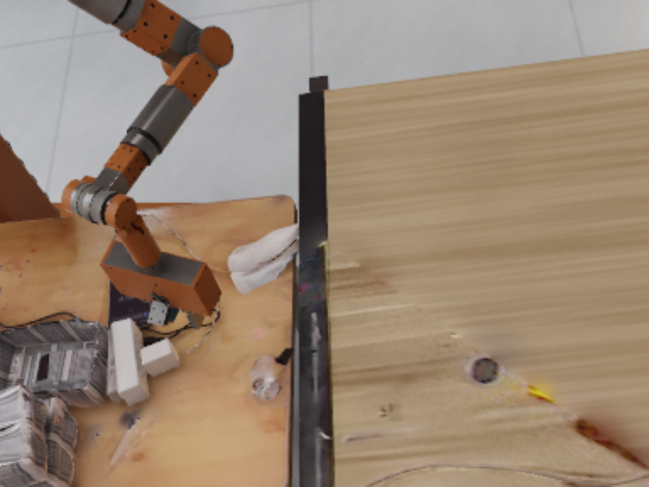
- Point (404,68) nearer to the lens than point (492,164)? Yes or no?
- no
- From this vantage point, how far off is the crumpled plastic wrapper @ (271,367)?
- 5.0 feet
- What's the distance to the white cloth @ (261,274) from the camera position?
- 5.3 feet
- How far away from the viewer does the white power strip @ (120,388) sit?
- 4.9 feet
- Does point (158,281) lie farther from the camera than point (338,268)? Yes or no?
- no
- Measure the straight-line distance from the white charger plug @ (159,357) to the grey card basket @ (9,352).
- 0.9 feet
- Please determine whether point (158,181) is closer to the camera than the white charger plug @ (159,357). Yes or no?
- no
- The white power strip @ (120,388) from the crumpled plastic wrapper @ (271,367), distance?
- 0.8 feet
